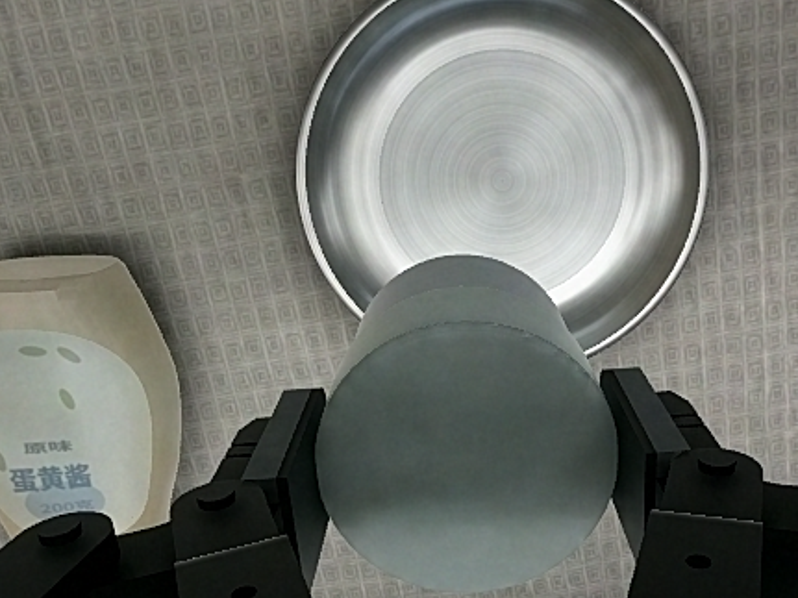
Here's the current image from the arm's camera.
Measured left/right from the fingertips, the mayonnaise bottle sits 12 cm left.
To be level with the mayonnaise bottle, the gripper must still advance 12 cm.
